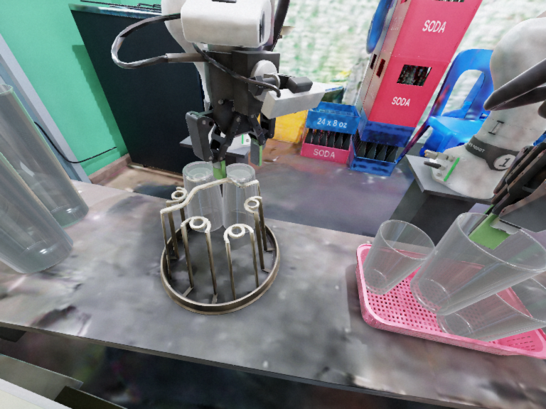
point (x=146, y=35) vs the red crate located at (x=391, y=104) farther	red crate located at (x=391, y=104)
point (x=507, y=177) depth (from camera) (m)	0.212
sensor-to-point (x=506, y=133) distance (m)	0.505
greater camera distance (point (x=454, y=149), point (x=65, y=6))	point (x=65, y=6)
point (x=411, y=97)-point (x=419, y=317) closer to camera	point (x=419, y=317)
